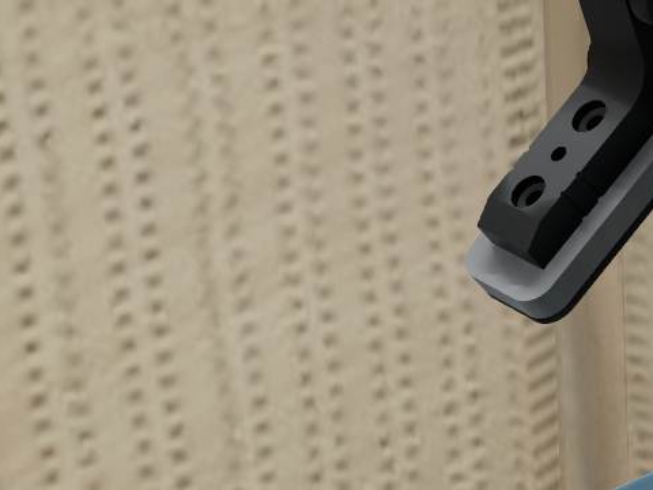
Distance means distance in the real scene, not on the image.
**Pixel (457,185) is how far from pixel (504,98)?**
About 6 cm apart.

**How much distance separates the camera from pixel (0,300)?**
Its depth is about 133 cm.

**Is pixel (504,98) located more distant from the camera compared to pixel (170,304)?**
yep

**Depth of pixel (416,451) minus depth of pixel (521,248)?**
Depth difference is 105 cm.

